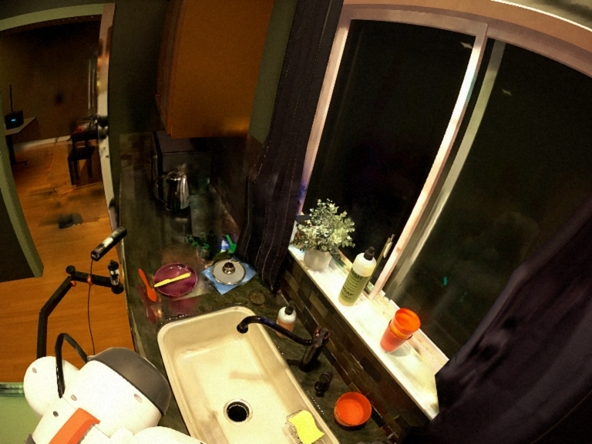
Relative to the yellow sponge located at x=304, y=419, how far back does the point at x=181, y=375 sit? 6.6 in
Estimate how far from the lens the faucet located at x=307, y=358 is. 31.8 in
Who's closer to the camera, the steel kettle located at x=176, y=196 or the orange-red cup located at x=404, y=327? the orange-red cup
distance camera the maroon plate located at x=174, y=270 43.4 in
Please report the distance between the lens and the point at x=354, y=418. 27.9 in
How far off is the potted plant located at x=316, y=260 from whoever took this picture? 34.7 in
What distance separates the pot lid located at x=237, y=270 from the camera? 46.0 in
